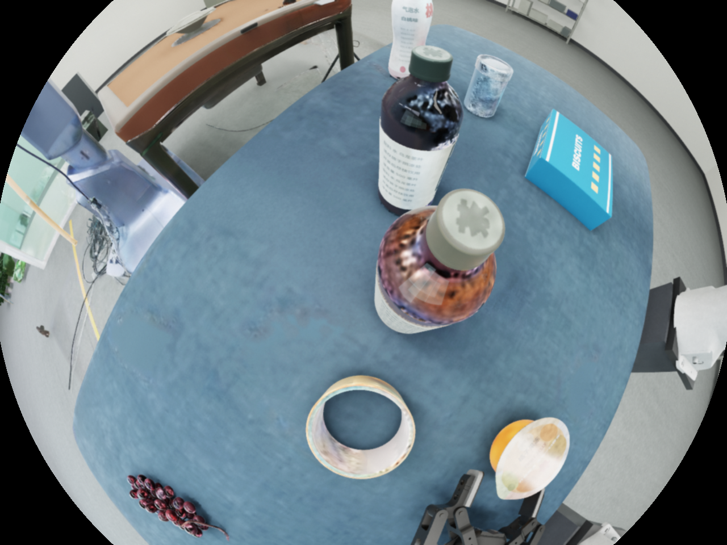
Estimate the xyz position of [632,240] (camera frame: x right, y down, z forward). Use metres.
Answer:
(0.479, -0.056, 0.269)

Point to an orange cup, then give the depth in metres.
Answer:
(530, 448), 0.159 metres

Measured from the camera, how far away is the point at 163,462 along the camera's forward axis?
0.661 ft

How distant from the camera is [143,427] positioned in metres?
0.215

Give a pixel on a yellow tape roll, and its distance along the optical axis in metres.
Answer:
(333, 450), 0.194 metres

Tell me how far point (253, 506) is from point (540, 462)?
1.049 feet

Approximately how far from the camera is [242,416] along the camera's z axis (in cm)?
22.7

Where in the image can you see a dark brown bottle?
(424, 112)

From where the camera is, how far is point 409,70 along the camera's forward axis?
5.24 inches

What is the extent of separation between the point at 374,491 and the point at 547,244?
360 mm

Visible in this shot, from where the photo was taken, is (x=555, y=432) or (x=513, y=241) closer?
(x=555, y=432)

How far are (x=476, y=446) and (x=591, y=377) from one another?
0.186 metres

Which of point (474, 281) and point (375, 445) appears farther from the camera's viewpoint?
point (375, 445)

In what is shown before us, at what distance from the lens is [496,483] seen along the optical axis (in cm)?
15.2

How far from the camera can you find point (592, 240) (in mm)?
271

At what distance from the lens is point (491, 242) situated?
0.081m

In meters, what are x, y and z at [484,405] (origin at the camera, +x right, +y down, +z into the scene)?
(0.128, 0.140, 0.224)

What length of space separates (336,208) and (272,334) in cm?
15.9

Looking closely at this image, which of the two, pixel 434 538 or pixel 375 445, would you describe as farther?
pixel 375 445

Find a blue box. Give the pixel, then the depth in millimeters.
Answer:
(585, 170), 246 millimeters

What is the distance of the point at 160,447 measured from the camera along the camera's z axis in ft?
0.682
